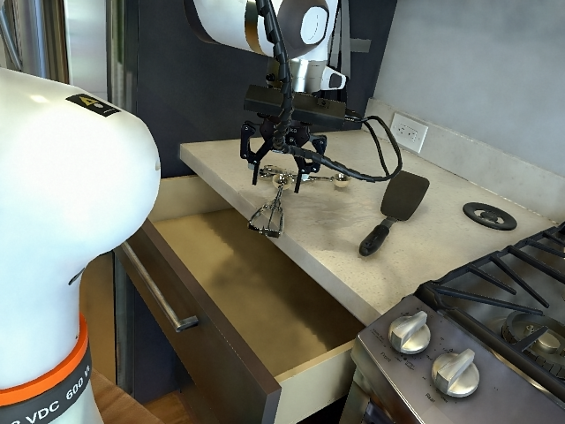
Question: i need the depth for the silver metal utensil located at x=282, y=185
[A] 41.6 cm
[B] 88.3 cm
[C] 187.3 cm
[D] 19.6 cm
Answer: [B] 88.3 cm

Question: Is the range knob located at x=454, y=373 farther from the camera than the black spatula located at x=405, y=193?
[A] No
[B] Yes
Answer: [A] No

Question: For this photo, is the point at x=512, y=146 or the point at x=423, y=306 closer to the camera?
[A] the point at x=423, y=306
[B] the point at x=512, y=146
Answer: [A] the point at x=423, y=306

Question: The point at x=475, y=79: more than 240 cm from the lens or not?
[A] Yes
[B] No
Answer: [B] No

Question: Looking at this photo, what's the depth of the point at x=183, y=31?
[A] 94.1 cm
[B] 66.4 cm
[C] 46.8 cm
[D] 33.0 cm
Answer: [A] 94.1 cm

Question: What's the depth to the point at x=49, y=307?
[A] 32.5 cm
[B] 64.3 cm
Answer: [A] 32.5 cm

